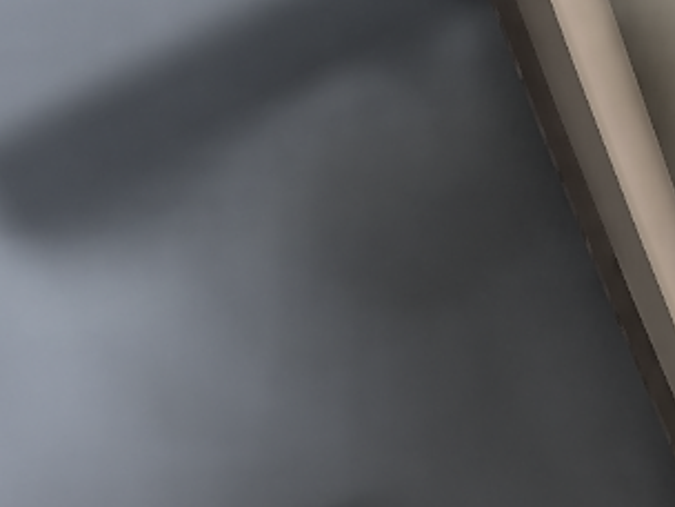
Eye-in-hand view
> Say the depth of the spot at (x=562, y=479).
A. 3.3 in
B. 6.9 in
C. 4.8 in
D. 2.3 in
B. 6.9 in
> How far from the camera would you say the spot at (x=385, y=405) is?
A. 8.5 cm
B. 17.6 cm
B. 17.6 cm
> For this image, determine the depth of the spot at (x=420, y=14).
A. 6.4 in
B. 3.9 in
A. 6.4 in
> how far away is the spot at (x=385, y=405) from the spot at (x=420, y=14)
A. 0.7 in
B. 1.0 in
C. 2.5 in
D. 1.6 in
D. 1.6 in
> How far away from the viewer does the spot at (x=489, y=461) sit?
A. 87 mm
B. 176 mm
B. 176 mm
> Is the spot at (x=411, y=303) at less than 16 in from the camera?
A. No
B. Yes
B. Yes
